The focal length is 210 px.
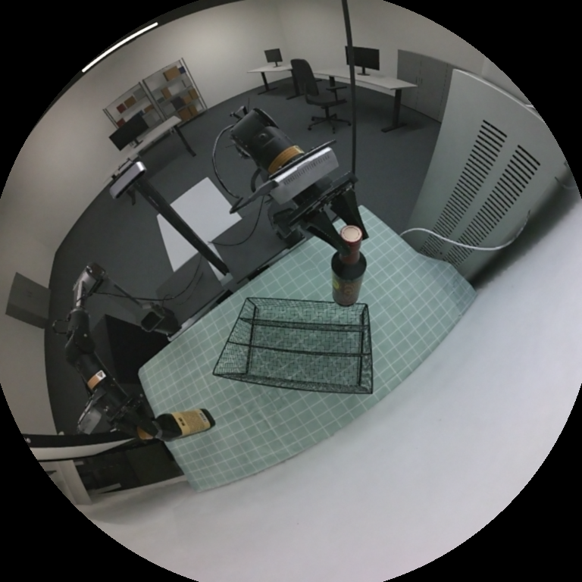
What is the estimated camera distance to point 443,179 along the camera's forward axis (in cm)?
48.1

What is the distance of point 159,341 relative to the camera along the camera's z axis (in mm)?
1393

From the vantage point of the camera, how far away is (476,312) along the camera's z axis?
1.549ft

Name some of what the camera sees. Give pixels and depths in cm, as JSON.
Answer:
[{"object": "dark seasoning bottle", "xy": [342, 280], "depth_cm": 34.9}, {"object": "black wire rack", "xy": [353, 328], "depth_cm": 54.4}]

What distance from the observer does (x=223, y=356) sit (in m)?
0.693

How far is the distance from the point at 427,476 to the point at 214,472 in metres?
0.750

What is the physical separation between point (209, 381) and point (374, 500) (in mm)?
654

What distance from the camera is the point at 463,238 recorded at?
56.0cm

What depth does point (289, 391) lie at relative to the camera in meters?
0.614

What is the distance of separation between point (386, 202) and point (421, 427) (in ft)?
6.218

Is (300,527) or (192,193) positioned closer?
(300,527)

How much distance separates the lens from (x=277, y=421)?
0.580m

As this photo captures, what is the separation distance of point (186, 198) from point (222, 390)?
1.047 metres

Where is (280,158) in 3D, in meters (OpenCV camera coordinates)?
(-0.014, -0.172, 0.235)

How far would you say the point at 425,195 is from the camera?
1.962 feet

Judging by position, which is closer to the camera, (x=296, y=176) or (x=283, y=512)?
(x=296, y=176)

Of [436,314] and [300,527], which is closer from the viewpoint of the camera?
[300,527]

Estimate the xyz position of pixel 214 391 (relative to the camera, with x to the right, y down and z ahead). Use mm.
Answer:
(-269, 355, 652)
